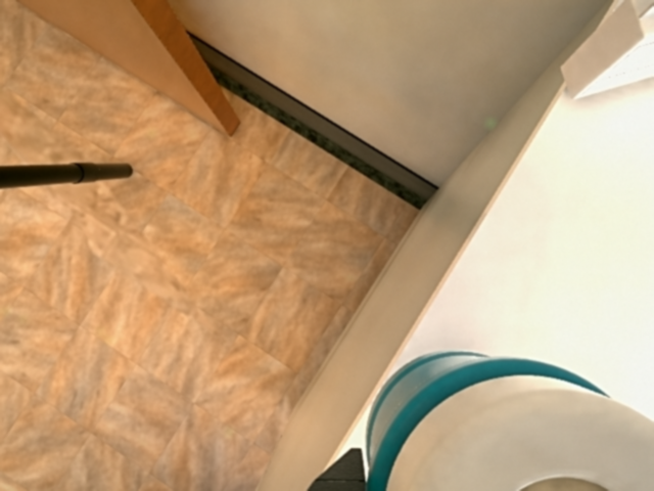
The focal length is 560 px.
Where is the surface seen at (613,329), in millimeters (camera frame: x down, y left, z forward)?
(34, -115, 226)

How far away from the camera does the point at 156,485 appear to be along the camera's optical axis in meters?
1.048

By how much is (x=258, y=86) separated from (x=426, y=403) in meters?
0.972

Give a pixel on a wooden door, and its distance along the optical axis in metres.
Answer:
[162, 62], 0.799 metres

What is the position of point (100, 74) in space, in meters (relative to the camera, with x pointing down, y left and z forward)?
(-0.339, 0.448, 1.118)

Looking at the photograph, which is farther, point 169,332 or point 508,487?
point 169,332

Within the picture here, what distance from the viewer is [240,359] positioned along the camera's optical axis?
106.3cm

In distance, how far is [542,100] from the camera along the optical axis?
0.328 meters

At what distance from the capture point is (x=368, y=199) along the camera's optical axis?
1.081m

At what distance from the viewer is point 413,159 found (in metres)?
0.884

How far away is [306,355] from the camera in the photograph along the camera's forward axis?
1060 millimetres

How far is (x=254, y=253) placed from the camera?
3.540ft

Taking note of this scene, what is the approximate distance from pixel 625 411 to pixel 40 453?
1186 millimetres

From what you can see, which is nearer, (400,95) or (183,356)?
(400,95)

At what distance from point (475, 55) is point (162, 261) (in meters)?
0.766

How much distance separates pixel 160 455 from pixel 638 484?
42.68 inches

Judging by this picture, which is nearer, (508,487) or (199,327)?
(508,487)

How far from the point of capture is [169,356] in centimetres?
106.7
